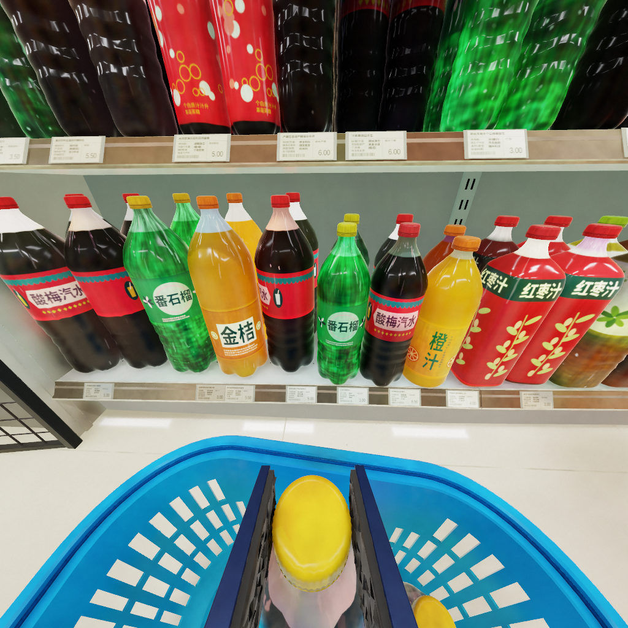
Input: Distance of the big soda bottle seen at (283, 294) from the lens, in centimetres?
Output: 36.3 cm
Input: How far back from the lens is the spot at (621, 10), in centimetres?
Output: 19.5 cm
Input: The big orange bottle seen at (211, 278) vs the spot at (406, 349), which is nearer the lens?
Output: the big orange bottle seen at (211, 278)
